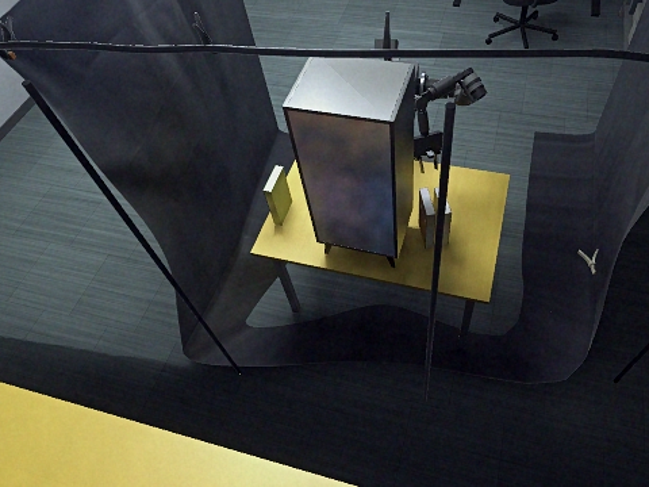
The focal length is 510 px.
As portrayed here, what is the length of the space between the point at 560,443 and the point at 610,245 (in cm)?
108.5

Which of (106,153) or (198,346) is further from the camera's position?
(198,346)

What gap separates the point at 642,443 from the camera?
2.510m

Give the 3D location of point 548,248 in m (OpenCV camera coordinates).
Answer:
(1.466, 0.031, 3.231)

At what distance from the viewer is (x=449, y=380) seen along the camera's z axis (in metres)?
2.839

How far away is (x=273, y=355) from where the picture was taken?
120.45 inches

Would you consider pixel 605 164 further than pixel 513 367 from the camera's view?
Yes

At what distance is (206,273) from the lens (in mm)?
3072

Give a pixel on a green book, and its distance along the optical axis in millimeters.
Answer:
(276, 198), 2552 millimeters

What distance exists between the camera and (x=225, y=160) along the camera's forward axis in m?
3.159

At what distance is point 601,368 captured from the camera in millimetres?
2755

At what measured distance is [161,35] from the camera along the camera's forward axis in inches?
89.80

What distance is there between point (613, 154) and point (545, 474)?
1.890 metres

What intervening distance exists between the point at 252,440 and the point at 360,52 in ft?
7.366

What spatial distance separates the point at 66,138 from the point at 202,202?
133.6 cm

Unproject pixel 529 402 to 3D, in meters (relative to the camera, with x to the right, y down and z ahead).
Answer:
(1.122, 0.871, 2.708)

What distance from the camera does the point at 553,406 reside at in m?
2.677

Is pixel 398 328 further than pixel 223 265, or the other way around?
pixel 223 265
